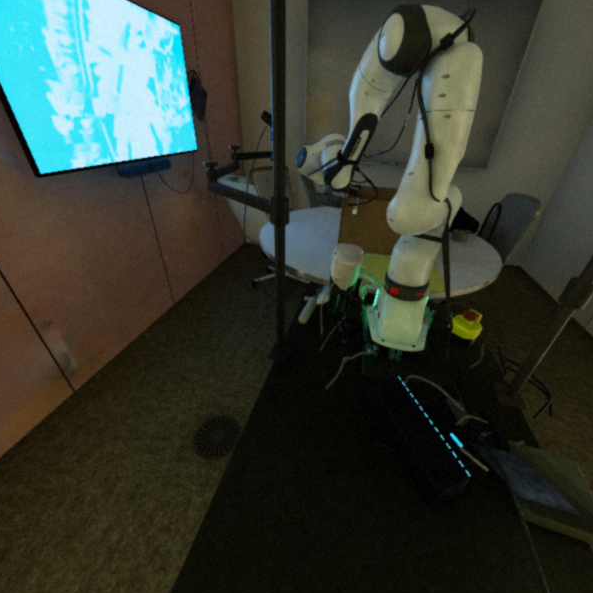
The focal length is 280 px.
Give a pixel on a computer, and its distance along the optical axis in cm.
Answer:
[399,409], 54.9 cm

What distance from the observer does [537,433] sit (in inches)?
53.40

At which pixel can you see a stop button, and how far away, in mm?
[465,324], 795 mm

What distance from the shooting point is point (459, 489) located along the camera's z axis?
0.448 meters

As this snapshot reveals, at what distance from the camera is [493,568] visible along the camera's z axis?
15.39 inches

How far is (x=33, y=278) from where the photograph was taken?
1.273m

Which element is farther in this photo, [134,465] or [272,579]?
[134,465]

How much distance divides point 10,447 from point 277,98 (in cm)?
179.4

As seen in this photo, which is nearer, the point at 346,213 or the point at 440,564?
the point at 440,564

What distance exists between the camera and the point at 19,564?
0.942 m

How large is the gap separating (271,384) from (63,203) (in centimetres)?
139.8

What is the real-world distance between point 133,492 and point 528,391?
210.0cm

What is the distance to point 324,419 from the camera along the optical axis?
597 millimetres

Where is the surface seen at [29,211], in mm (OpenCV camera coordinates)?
(-1132, -359, 1226)

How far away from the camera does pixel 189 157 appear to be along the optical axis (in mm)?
2211

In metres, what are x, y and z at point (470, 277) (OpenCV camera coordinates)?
(0.797, -0.085, 1.238)

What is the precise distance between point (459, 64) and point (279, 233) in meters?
0.453

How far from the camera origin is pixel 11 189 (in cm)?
115.6

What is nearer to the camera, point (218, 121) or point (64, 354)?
point (64, 354)
